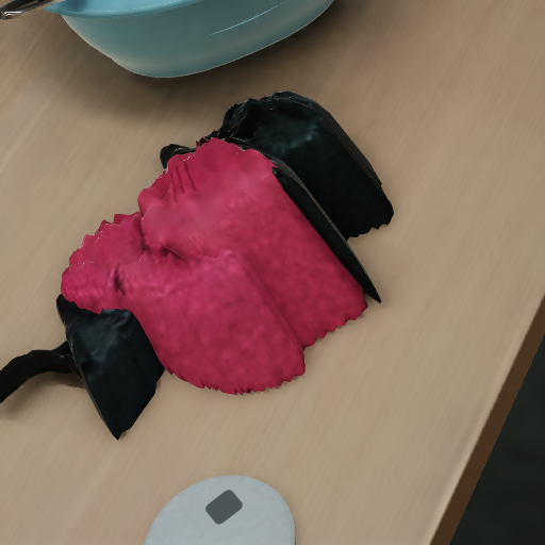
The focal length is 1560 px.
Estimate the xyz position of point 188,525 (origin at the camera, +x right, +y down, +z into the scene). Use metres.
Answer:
(-0.041, 0.125, 0.771)

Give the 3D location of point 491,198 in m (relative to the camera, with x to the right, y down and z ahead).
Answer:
(0.119, -0.040, 0.846)

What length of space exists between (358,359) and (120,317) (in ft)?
0.439

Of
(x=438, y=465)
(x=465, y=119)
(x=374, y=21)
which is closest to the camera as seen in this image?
(x=438, y=465)

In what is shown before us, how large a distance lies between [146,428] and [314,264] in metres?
0.124

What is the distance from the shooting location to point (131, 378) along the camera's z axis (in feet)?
2.714

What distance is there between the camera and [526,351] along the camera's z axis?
794 millimetres

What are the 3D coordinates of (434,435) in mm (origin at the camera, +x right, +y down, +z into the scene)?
(80, 80, 766)

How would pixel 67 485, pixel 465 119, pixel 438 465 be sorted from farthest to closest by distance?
pixel 465 119, pixel 67 485, pixel 438 465

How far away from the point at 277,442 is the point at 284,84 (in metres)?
0.254

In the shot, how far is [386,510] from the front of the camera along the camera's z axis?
2.454ft

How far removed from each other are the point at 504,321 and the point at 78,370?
227 mm

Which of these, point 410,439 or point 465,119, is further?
point 465,119

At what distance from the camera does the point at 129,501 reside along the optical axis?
2.603 feet

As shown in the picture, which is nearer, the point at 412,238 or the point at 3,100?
the point at 412,238

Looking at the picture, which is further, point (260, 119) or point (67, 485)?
point (260, 119)

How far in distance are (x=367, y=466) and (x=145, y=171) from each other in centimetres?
26.1

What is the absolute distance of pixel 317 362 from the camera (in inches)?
32.00

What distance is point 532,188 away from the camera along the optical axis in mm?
842

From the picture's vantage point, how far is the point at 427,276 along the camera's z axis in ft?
2.711

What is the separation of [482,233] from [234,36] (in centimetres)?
20.7

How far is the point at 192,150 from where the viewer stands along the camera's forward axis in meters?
0.905

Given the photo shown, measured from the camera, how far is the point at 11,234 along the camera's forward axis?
93.4 centimetres
